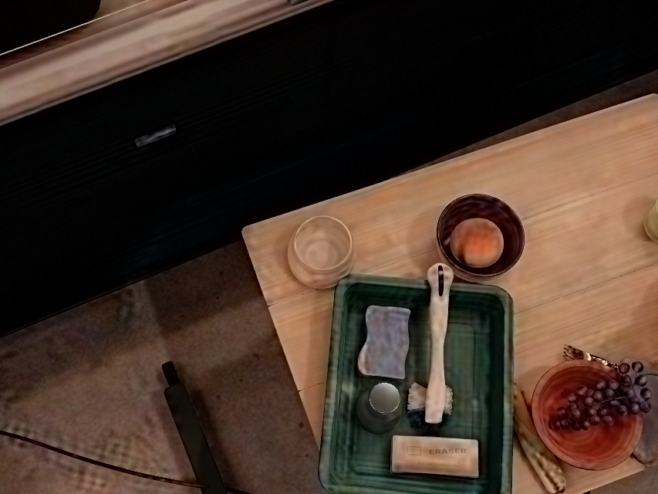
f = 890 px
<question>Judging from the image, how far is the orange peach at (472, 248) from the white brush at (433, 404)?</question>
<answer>Roughly 0.8 ft.</answer>
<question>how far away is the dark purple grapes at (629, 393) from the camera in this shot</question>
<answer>Roughly 4.4 ft.</answer>
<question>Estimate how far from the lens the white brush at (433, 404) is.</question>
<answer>Roughly 4.5 ft.</answer>
